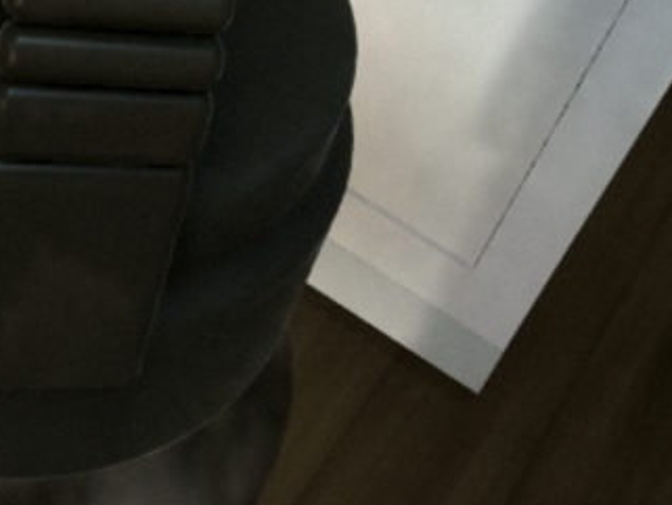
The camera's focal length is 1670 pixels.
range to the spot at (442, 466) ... 1.46 meters
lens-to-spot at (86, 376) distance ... 0.16 meters
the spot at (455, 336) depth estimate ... 1.41 meters
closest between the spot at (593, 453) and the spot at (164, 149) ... the spot at (164, 149)
